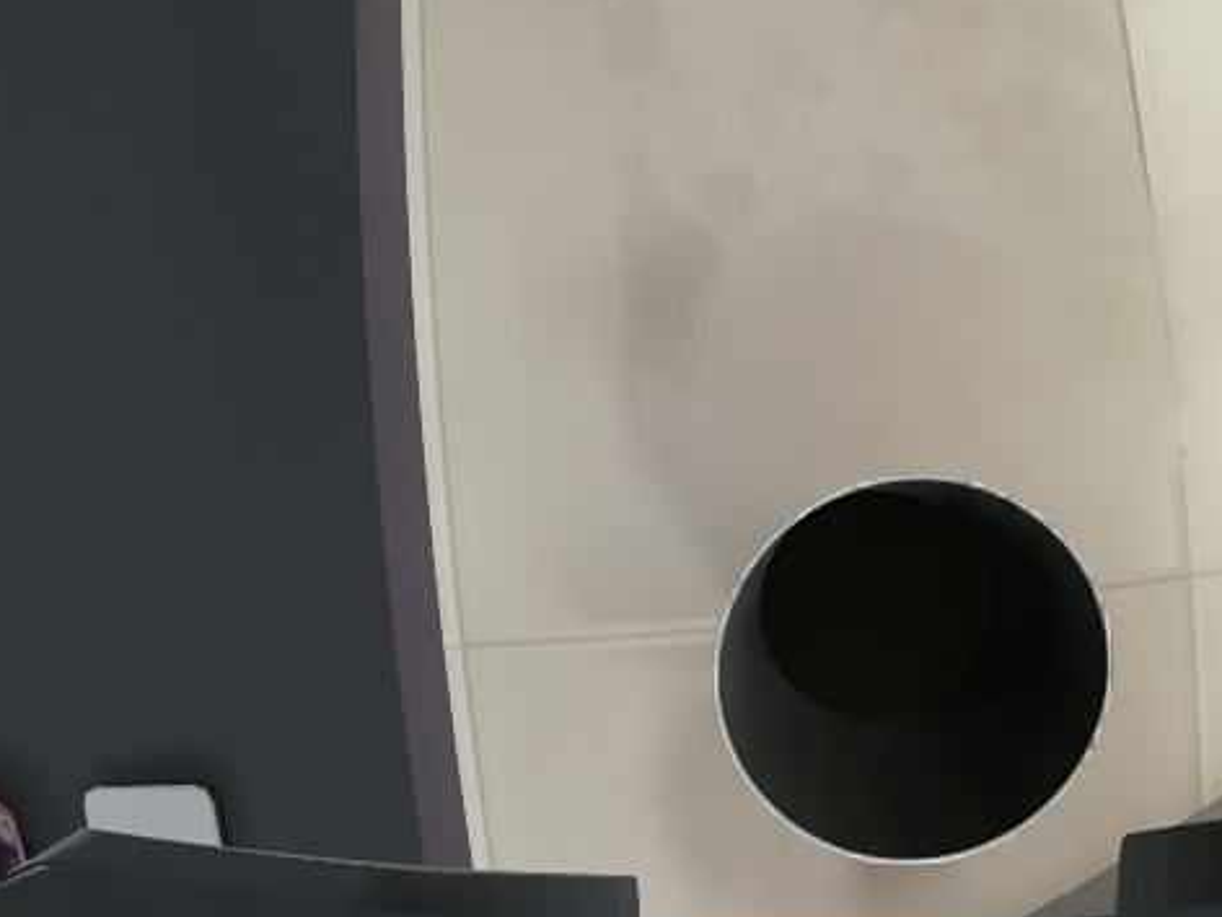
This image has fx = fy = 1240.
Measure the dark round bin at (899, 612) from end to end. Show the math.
Real span ~ 24.4 cm
Opposite edges: (711, 668), (1113, 668)
Span in pixels = 1113 - 711 = 402 px
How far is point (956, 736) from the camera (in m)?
0.88
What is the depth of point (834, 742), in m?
0.90
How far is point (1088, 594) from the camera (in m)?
0.72
